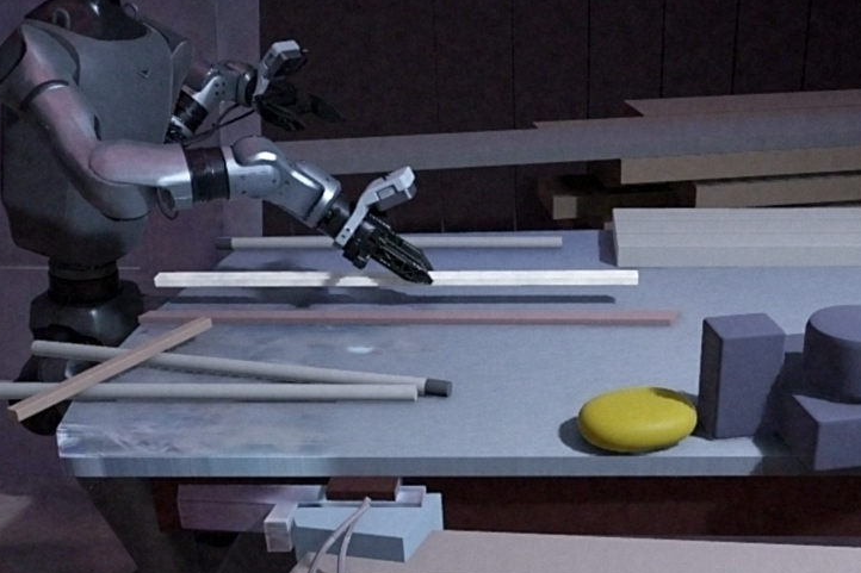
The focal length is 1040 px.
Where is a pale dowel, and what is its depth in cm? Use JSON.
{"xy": [235, 391], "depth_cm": 99.1}
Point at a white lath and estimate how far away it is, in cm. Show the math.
Position in the image: (599, 278)
Edges: (155, 279), (637, 277)
Size in pixels = sqrt((637 - 155)^2 + (279 - 277)^2) = 482 px
True size: about 55.9 cm
Depth = focal length * true size / size in pixels = 1040 * 55.9 / 482 = 120.6 cm
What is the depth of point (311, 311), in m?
1.187
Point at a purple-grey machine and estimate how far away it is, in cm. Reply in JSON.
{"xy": [822, 384], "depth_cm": 87.0}
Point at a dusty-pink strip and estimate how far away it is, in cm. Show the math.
Position in the image: (656, 316)
Edges: (138, 317), (680, 317)
Size in pixels = 680 - 138 = 542 px
True size: about 61.4 cm
Depth = focal length * true size / size in pixels = 1040 * 61.4 / 542 = 117.8 cm
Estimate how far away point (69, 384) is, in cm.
97.6
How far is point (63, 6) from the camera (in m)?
1.198
